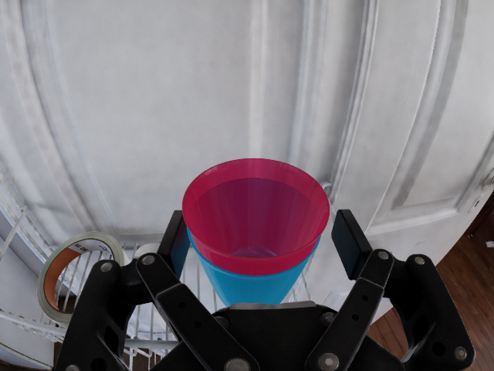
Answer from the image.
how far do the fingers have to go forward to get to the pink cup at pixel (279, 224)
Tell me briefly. The pink cup at pixel (279, 224): 0.7 in.
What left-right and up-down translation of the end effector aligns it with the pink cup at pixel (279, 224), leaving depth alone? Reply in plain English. 0.6 in right and 0.9 in down to line up with the pink cup at pixel (279, 224).
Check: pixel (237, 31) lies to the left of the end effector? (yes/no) Yes.
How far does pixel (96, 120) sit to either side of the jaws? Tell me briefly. Looks like 4.6 in left.
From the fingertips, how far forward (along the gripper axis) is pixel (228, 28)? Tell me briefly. Close to 1.1 in.
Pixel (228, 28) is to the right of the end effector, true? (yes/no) No.
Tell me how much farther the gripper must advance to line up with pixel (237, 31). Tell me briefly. Approximately 1.1 in.
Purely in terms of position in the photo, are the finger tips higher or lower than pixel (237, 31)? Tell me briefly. In the photo, the finger tips appear lower than pixel (237, 31).
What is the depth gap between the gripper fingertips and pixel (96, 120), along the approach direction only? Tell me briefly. Something like 1.0 in.
